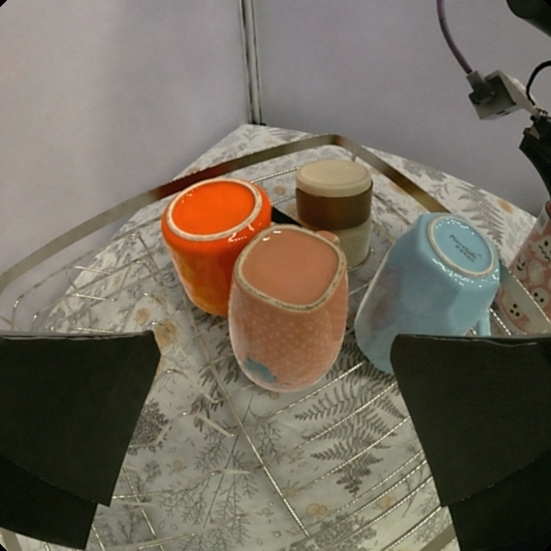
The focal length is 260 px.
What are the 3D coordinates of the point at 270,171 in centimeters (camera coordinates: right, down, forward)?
(-0.8, -16.7, 40.5)

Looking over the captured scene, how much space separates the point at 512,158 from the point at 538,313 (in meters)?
0.471

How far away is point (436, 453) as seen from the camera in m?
0.053

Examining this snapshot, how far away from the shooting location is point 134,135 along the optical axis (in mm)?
311

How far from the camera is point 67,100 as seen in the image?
19.1 cm

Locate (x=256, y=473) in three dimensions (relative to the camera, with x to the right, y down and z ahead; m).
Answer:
(-0.016, 0.161, 0.173)

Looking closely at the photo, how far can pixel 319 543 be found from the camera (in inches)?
5.20

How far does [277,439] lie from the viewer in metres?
0.190

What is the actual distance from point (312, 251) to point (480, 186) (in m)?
0.574

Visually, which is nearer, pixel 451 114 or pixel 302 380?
pixel 302 380

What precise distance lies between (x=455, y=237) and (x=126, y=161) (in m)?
0.400

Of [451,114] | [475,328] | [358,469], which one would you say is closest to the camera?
[475,328]

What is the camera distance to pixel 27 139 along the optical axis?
0.169 metres

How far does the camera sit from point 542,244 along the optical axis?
0.474 ft

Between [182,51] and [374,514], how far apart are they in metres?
0.626

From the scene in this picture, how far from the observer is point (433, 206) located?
18.7 centimetres

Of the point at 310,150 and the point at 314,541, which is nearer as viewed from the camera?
the point at 314,541
